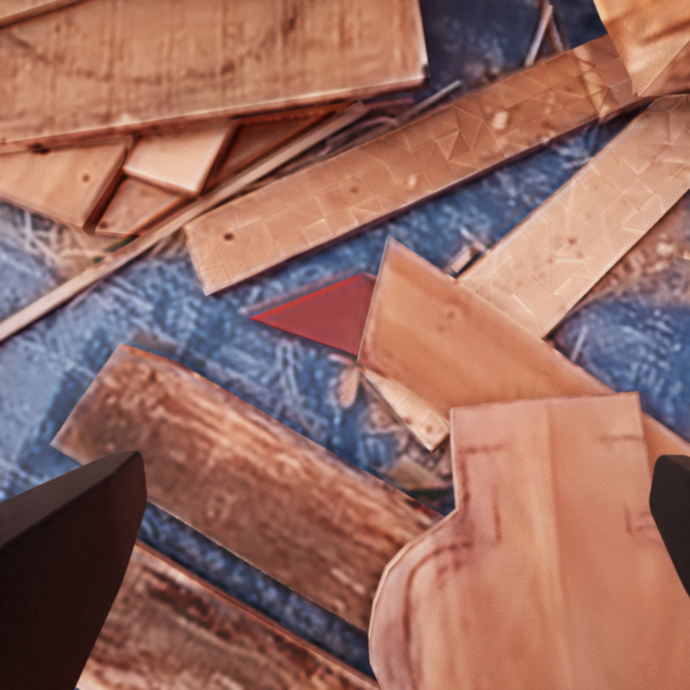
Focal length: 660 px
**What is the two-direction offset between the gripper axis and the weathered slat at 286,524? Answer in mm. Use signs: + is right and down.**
-33, 88

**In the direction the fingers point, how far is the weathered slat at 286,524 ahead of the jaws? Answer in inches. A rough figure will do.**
5

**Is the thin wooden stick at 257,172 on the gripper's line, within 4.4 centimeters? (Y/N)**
N

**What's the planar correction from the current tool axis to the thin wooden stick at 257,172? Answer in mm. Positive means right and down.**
-50, -39

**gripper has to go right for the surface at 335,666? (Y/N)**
N

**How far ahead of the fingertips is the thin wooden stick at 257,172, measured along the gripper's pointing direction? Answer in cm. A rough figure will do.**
20

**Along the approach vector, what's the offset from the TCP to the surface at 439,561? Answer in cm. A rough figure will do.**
11

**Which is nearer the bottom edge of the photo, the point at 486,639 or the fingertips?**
the point at 486,639

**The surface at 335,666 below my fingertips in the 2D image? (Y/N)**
Y

